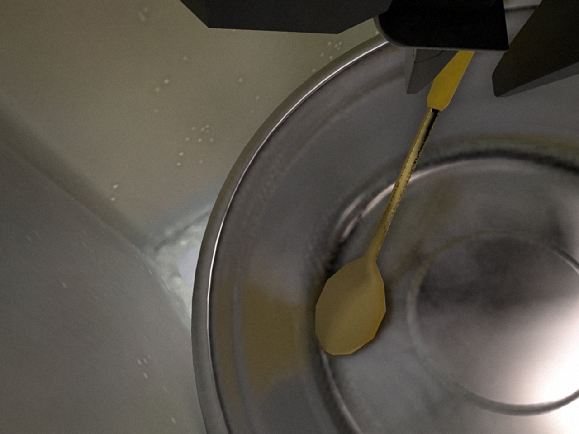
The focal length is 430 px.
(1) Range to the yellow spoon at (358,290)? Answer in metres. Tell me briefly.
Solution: Estimated at 0.203 m.
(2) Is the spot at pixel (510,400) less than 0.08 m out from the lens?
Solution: No
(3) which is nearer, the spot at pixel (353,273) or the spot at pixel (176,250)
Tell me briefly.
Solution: The spot at pixel (353,273) is closer to the camera.
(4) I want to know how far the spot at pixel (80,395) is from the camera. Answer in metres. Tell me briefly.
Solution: Looks like 0.091 m.
